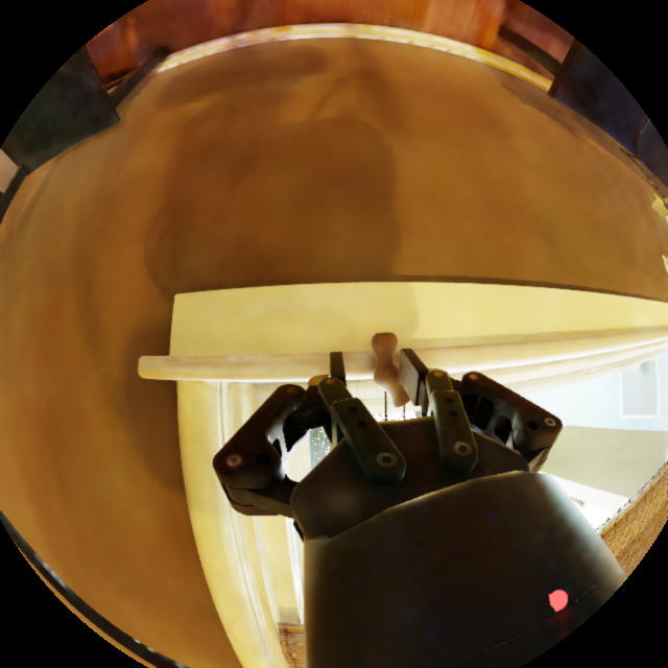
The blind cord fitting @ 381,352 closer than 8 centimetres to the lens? Nope.
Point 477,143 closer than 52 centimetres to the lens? Yep.
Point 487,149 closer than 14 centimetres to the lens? Nope.
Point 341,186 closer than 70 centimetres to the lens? Yep.
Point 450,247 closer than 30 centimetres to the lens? Yep.
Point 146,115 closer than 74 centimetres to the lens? Yep.
